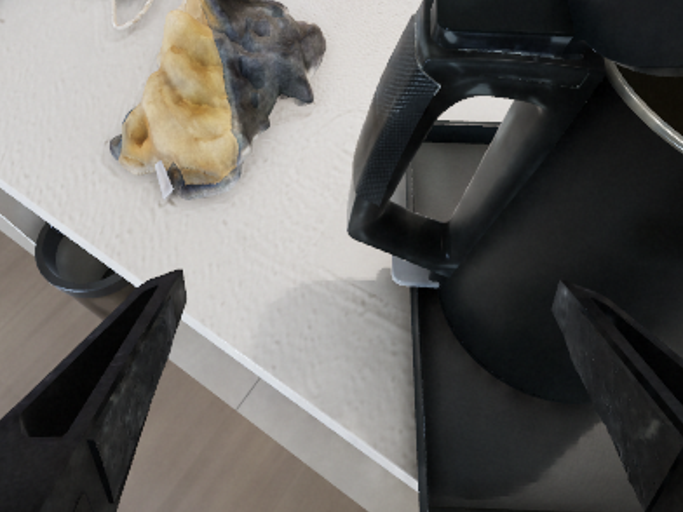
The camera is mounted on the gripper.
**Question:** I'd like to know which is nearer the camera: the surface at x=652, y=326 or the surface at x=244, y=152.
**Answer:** surface at x=652, y=326

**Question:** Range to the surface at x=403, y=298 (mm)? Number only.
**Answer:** 287

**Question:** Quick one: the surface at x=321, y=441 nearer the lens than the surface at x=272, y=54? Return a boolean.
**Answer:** False

